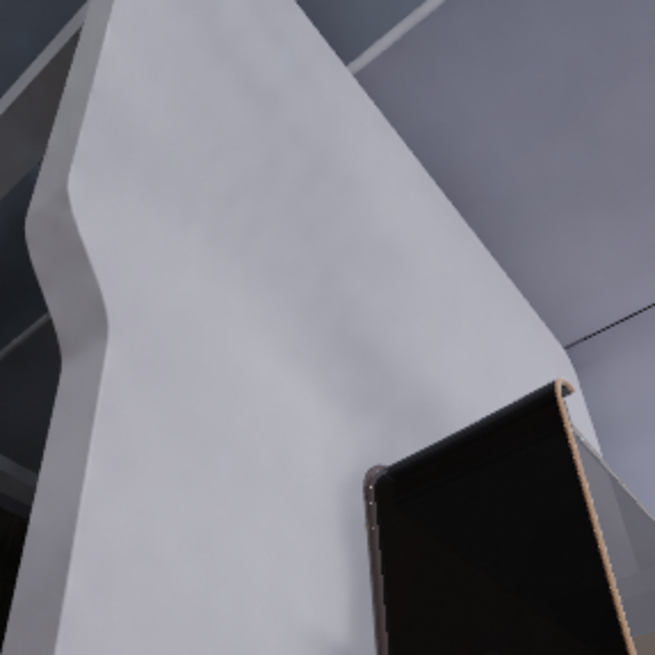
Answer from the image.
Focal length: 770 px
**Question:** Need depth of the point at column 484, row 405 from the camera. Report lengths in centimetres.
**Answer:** Depth: 52.8 cm.

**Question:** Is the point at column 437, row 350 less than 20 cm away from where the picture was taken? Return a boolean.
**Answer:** False

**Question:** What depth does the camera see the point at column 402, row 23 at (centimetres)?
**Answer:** 62.8 cm or so.

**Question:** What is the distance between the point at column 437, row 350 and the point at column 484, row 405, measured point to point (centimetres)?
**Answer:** Around 6.1 cm, point to point.

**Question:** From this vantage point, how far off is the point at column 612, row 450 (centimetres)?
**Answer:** 77.7 cm from the camera.

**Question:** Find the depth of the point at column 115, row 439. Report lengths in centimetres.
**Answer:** The point at column 115, row 439 sits about 21.4 cm away.

